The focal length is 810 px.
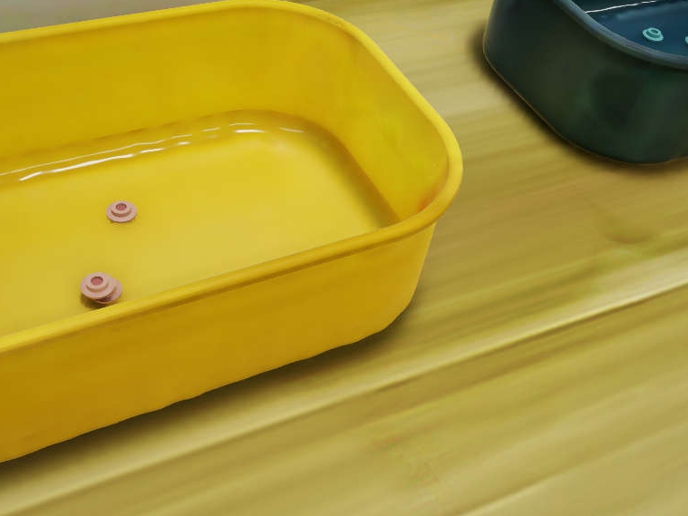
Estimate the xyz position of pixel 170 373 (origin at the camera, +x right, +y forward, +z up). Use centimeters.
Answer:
(-5.2, 24.0, -3.5)

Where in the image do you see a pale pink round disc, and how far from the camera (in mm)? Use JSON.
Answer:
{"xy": [100, 280], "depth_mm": 278}

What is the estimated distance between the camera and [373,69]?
0.306 m

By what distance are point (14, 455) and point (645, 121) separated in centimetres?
28.3

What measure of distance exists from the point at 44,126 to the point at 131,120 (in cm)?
3.4

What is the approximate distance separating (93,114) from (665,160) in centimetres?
25.3

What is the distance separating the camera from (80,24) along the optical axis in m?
0.290

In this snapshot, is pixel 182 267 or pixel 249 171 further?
pixel 249 171

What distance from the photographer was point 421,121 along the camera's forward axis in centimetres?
28.6

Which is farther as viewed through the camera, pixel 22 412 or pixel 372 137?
pixel 372 137

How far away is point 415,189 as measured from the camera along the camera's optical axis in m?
0.300

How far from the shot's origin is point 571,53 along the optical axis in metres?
0.358

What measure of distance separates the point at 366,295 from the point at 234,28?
0.129 metres

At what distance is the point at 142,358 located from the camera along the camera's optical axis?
22.9 cm

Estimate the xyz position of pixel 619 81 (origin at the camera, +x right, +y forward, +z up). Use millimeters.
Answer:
(117, 346, 75)

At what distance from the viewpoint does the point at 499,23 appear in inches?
15.65

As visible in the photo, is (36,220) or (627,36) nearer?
(36,220)

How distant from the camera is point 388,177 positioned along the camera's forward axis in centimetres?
31.6
